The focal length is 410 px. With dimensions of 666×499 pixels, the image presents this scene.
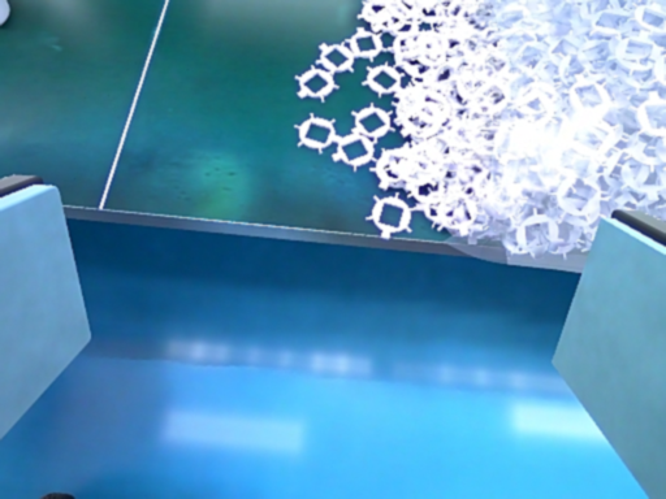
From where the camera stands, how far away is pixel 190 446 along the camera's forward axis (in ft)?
3.35

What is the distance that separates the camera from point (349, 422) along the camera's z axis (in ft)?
3.46

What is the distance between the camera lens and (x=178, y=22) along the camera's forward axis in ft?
1.60

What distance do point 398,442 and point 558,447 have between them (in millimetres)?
411

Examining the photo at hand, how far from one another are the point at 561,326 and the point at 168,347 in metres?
1.09

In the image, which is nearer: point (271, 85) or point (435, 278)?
point (271, 85)

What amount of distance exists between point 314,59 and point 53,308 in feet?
1.55

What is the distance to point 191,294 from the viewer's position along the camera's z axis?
1155mm

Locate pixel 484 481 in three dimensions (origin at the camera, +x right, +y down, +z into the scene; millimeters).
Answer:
(375, 574, 1019)

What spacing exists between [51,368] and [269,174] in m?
0.37

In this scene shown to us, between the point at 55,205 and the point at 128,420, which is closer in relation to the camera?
the point at 55,205

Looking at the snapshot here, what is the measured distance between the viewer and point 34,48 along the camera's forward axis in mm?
467

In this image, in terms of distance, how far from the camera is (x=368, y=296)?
3.845ft

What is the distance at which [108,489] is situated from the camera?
0.98 meters

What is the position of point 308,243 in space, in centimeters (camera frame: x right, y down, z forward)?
(-7.1, -1.7, 122.2)

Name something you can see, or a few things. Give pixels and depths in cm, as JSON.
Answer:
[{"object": "white ring", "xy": [321, 124], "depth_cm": 44.1}]

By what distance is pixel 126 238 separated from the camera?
47.46 inches

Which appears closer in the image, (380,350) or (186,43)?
(186,43)
